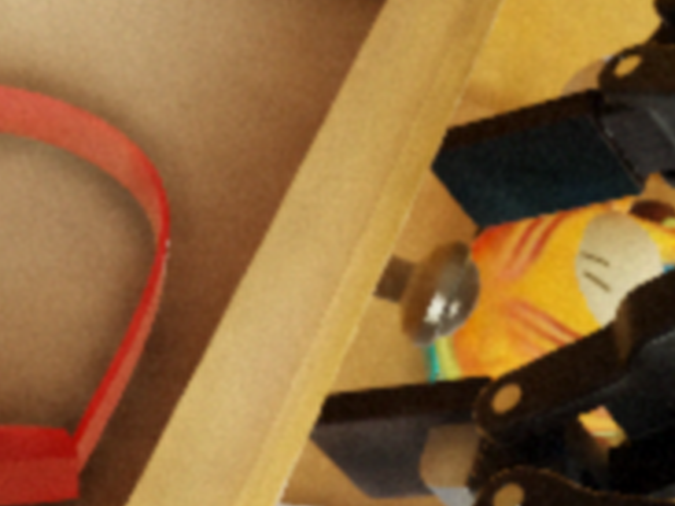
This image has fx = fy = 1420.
Give me the depth of the surface at (396,160). In centimetres, please. Answer in a sentence. Answer: The depth is 23.2 cm.
Give me the depth of the surface at (138,86). In centimetres, please. Answer in a sentence. Answer: The depth is 31.7 cm.
Give me the depth of the surface at (367,20). In centimetres, please. Answer in a sentence. Answer: The depth is 34.0 cm.
Give me the depth of the surface at (153,90). In centimetres, please. Answer in a sentence. Answer: The depth is 31.7 cm.
Give me the depth of the surface at (130,83). In centimetres, please. Answer in a sentence. Answer: The depth is 31.7 cm.
Give me the depth of the surface at (212,267). In centimetres, please. Answer in a sentence. Answer: The depth is 29.7 cm.
Distance of the surface at (396,160) relative to the surface at (153,90)? In centimetres, please. Tell me briefly. Answer: Roughly 10.1 cm in a straight line.
